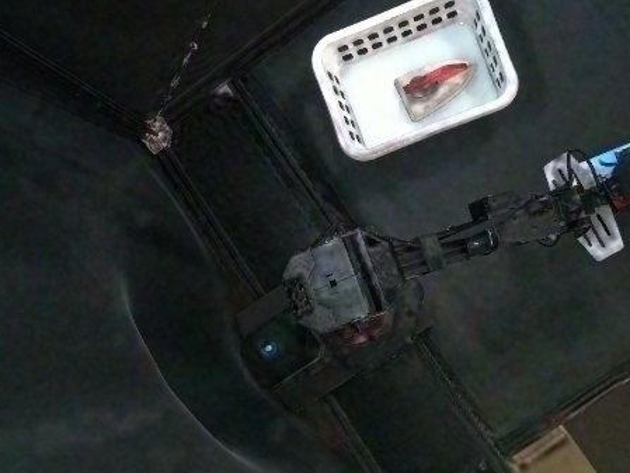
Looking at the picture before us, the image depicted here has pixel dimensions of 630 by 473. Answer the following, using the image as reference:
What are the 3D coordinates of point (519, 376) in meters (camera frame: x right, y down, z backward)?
(0.314, 0.215, -1.474)

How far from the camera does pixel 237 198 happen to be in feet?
5.211

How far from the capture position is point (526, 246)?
1.490 metres

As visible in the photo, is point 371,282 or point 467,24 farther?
point 467,24

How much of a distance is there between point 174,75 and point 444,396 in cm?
64.8

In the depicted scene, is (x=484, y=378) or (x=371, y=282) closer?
(x=371, y=282)

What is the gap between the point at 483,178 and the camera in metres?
1.512

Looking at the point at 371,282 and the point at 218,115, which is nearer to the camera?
the point at 371,282

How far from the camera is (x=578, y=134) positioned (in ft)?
4.886

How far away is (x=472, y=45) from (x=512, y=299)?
404 millimetres

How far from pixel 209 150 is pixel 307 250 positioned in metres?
0.576

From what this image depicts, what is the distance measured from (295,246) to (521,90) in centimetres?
43.2

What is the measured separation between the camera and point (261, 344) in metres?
1.479

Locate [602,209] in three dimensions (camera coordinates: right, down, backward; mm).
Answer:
(385, -35, -1295)

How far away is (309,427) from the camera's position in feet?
4.832

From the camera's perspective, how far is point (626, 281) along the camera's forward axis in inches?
57.34

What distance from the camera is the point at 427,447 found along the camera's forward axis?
4.900 ft
